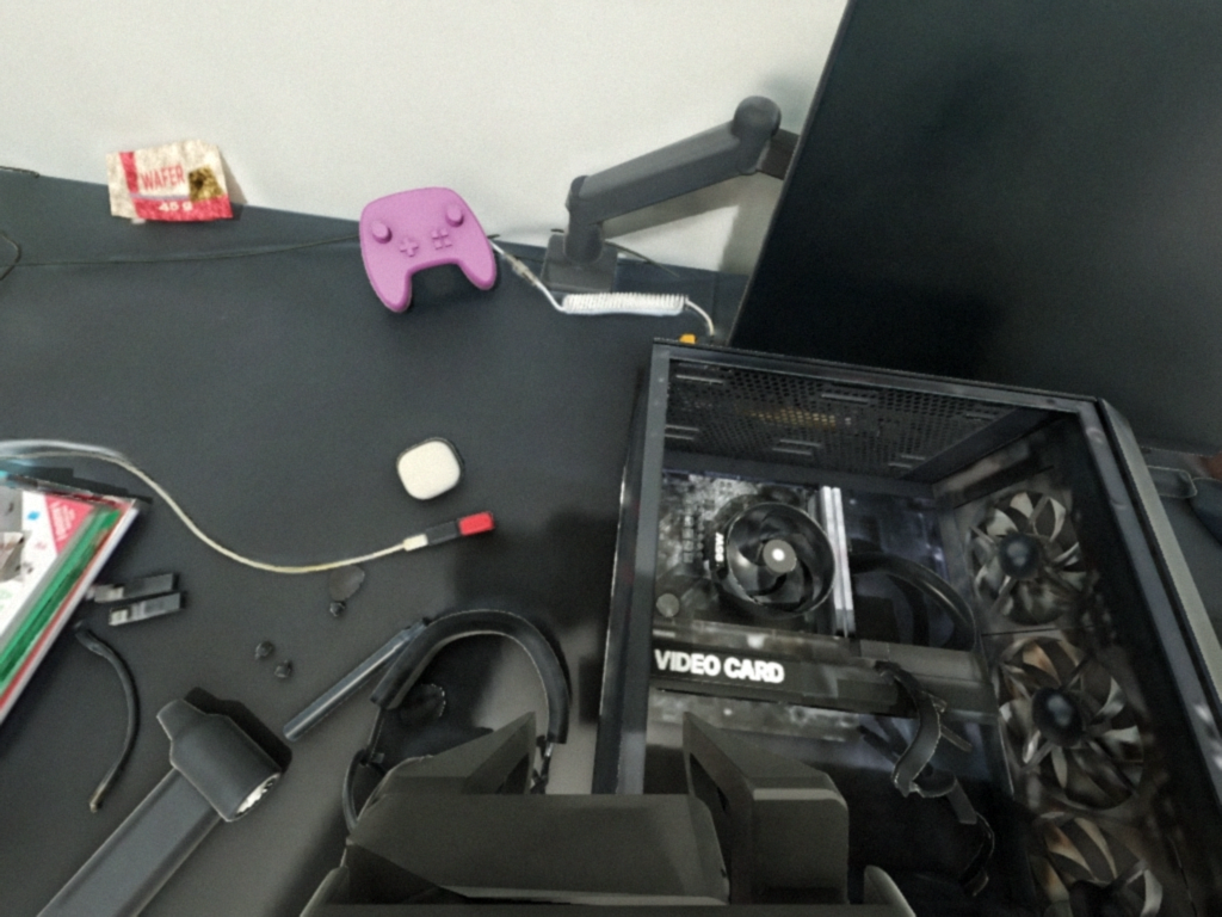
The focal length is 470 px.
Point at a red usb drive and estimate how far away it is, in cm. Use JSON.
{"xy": [466, 529], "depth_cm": 46.4}
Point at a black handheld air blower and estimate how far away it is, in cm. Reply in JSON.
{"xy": [209, 744], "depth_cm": 35.3}
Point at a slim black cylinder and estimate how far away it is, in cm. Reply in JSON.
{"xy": [294, 725], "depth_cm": 38.1}
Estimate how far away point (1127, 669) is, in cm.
30.9
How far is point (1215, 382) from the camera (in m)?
0.435
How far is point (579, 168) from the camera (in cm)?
54.6
